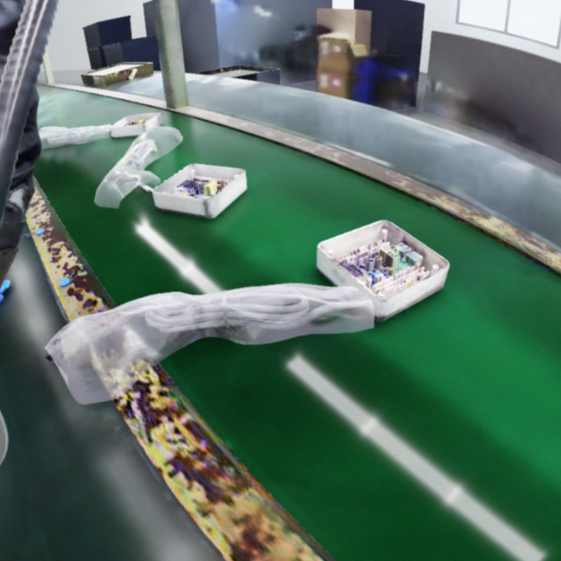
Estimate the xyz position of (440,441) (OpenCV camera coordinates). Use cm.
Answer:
(10.7, 10.6, 22.5)

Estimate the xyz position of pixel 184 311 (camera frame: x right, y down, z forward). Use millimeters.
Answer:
(-74, 23, 290)

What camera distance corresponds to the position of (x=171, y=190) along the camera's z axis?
496 mm

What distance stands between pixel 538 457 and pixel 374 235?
10.31 inches

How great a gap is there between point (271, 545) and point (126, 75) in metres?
1.797

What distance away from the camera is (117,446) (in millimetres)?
223

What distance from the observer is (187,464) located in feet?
0.702

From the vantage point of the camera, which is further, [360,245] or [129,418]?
[360,245]

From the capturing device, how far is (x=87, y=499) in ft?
0.630

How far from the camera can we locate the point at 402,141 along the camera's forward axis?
65.4 centimetres

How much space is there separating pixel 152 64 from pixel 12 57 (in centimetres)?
178.1

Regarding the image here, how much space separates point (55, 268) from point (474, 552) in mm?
458

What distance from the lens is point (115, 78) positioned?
143.2 cm

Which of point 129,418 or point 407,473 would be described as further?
point 129,418

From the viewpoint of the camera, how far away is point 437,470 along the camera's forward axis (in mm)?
209

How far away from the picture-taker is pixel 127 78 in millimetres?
1467

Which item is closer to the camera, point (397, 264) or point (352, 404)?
point (352, 404)
